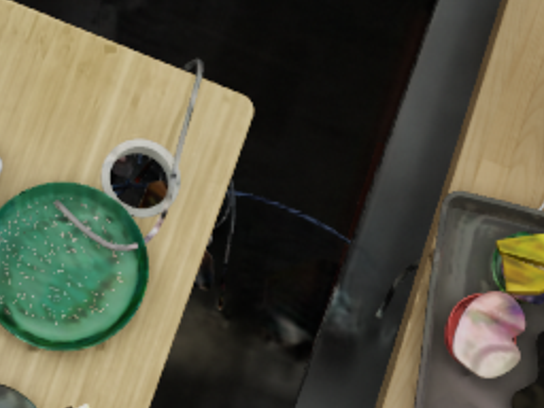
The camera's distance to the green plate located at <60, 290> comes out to 1.6 m.
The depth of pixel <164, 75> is 1.7 m.
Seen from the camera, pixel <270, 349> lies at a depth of 2.4 m.
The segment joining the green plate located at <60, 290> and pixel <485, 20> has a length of 1.2 m.
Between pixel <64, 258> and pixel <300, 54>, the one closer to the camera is pixel <64, 258>.
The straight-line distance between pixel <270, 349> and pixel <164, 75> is 0.8 m.
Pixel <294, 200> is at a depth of 2.5 m.
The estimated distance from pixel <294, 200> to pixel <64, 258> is 0.9 m.
